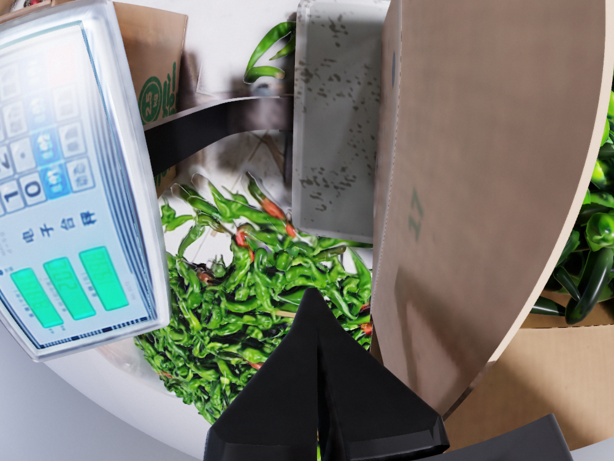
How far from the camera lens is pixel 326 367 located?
61mm

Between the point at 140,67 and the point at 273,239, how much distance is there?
33.7 centimetres

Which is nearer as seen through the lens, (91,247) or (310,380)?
(310,380)

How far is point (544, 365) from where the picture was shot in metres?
0.128

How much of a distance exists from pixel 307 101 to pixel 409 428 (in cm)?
31.6

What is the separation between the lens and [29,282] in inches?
5.20

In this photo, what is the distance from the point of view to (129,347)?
0.916 meters

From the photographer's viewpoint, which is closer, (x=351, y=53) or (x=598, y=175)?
(x=598, y=175)

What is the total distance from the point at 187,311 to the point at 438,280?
641mm

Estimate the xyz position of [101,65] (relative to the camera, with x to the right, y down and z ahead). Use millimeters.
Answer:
(-104, -84, 105)

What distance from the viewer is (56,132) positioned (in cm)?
10.9

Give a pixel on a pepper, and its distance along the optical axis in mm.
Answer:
(257, 198), 479 mm

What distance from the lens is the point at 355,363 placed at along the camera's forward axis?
0.202 ft

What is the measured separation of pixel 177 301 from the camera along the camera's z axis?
61.0cm

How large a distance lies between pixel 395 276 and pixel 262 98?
12.22 inches

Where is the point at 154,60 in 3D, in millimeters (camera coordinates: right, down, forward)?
(-197, -219, 295)

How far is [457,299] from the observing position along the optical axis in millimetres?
67

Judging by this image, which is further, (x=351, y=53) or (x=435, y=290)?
(x=351, y=53)
